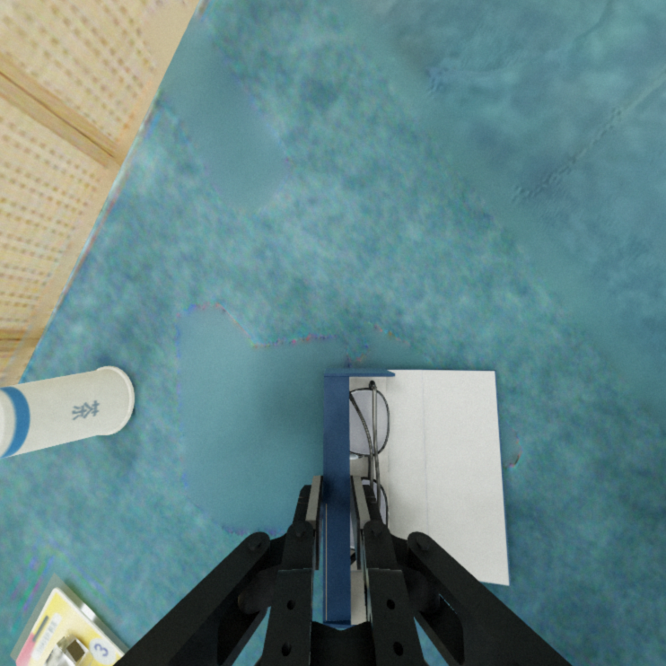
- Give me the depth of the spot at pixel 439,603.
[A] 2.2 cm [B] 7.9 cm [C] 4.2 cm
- B
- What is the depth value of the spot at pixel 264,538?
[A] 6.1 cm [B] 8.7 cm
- B
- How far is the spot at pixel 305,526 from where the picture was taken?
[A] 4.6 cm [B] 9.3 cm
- B
